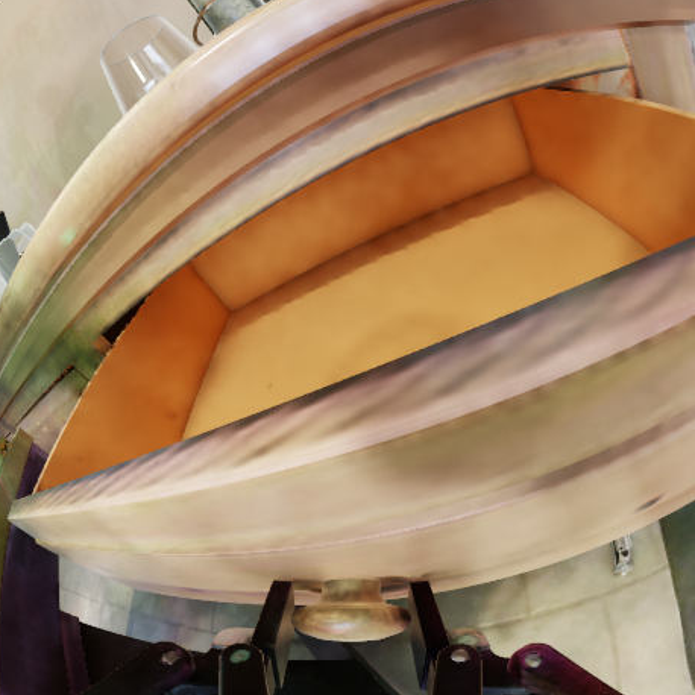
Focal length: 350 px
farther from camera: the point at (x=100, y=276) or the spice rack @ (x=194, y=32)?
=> The point at (x=100, y=276) lies farther out.
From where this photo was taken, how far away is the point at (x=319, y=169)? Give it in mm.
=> The camera is 208 mm from the point at (x=319, y=169).
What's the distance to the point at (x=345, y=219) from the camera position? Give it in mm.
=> I'd estimate 435 mm.
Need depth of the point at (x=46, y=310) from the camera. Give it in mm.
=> Estimated at 252 mm.
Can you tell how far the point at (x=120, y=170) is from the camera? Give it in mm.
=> That's 158 mm.
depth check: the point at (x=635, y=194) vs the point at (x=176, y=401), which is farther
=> The point at (x=176, y=401) is more distant.
